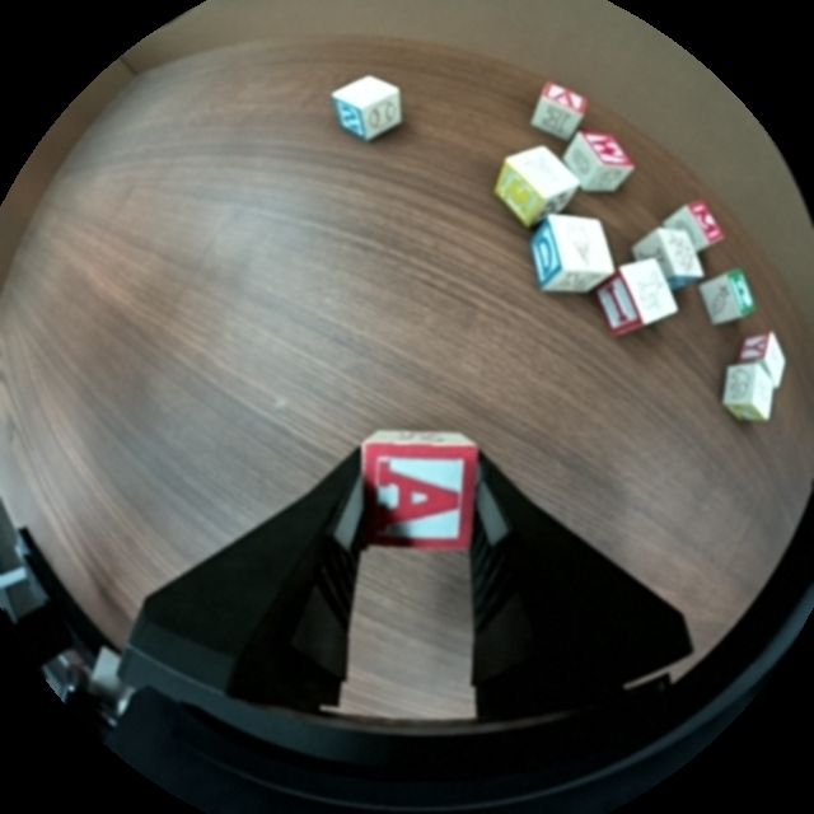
[request] Are my fingertips within 50 cm of the red letter block at 597,153? Answer in JSON.
[reply] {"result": true}
[request] What left-right shift would put the TCP in line with the white block at 580,252? (in cm) Answer in JSON. Positive means left.
[reply] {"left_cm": -7.4}
[request] How far does the hand need to go straight ahead to be even with the white block at 580,252? (in cm) Answer in JSON.
[reply] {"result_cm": 7.1}
